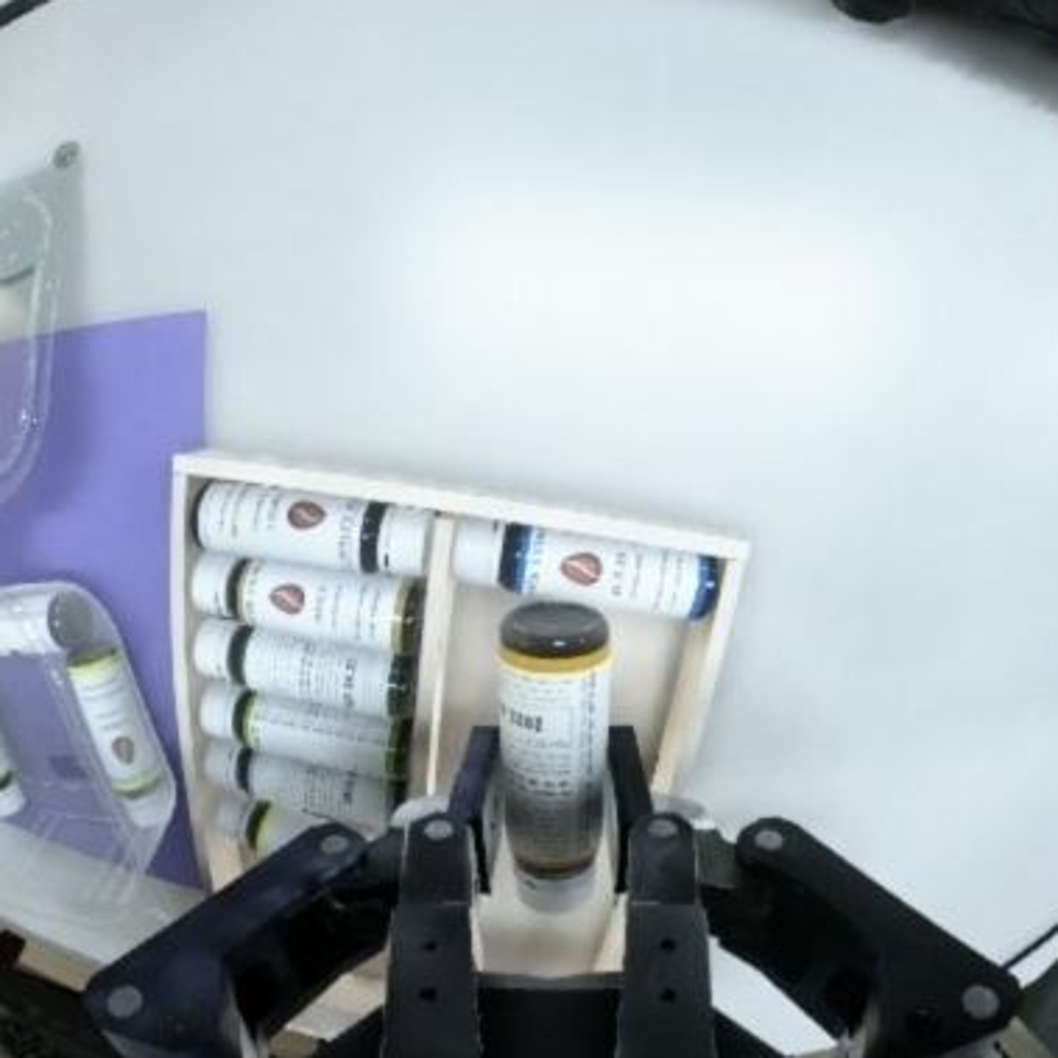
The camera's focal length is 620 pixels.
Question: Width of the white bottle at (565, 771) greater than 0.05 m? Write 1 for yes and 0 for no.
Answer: 0

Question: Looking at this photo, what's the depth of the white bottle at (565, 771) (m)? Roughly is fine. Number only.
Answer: 0.12

